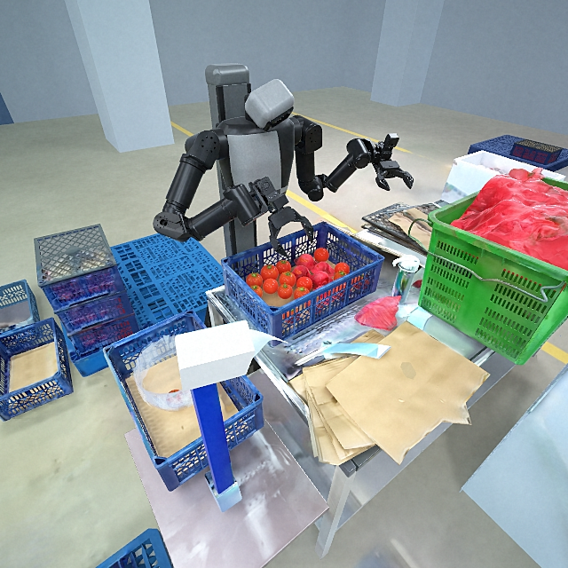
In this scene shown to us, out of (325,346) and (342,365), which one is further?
(325,346)

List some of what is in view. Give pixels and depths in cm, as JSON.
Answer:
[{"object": "blue crate", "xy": [123, 374], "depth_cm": 126.4}, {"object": "green crate", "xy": [475, 311], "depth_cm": 107.5}, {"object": "white scale display", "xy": [196, 363], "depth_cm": 54.1}]

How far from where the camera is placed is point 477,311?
3.514 ft

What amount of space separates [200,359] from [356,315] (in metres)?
0.770

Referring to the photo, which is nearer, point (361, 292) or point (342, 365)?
point (342, 365)

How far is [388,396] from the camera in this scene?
931 mm

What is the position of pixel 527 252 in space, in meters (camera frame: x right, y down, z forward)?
(0.646, -0.084, 0.892)

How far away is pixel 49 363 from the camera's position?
2.020m

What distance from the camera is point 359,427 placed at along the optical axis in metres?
0.856

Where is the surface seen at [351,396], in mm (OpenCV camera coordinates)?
(187, 309, 927)

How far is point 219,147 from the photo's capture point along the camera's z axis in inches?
45.24

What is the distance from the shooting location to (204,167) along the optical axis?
1.168 metres

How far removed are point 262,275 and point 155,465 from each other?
70.7 cm

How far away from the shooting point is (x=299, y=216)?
113.3 centimetres

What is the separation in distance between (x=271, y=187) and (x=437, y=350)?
730 millimetres

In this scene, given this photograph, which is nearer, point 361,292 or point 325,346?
point 325,346

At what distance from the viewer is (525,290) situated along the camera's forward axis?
0.916 m

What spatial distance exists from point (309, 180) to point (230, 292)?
65.1 centimetres
